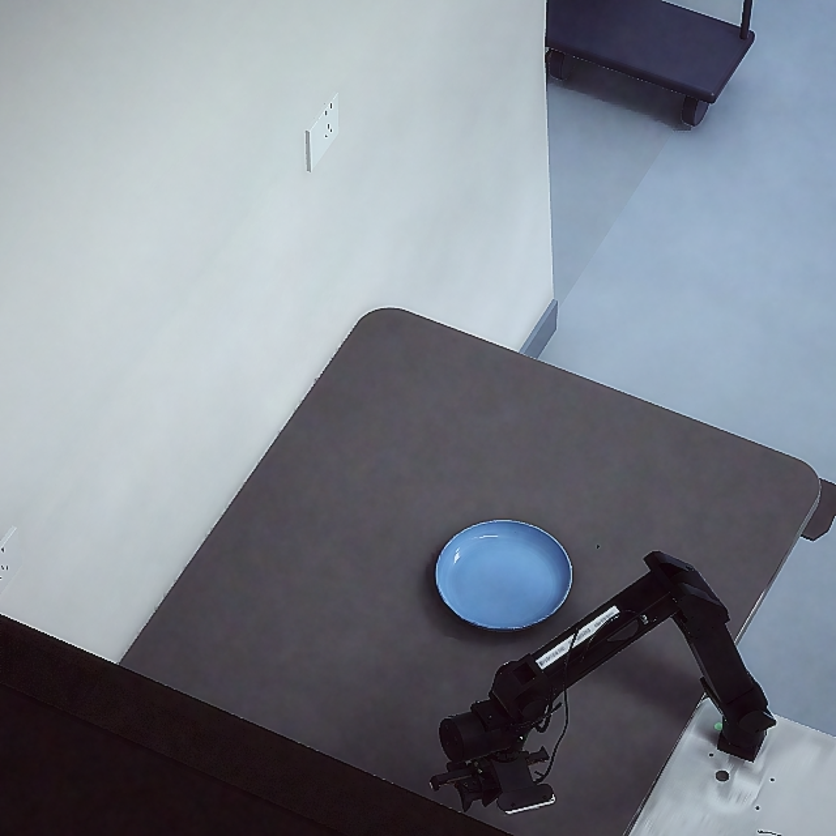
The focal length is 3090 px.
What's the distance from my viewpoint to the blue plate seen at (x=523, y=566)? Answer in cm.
451

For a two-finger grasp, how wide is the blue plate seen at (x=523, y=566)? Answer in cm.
20

